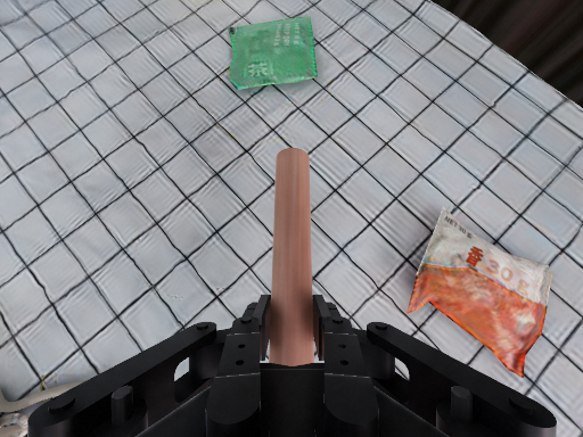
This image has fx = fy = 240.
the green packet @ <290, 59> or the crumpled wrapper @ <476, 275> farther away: green packet
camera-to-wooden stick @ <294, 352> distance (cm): 12.7
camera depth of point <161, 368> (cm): 8.0
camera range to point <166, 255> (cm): 22.7
